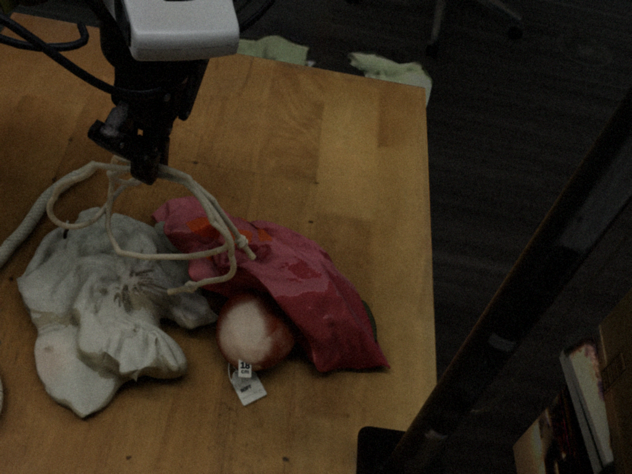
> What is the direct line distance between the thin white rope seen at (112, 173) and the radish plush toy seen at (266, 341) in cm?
21.0 centimetres
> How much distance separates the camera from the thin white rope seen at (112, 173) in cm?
65.6 centimetres
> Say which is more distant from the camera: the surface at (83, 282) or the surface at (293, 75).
the surface at (293, 75)
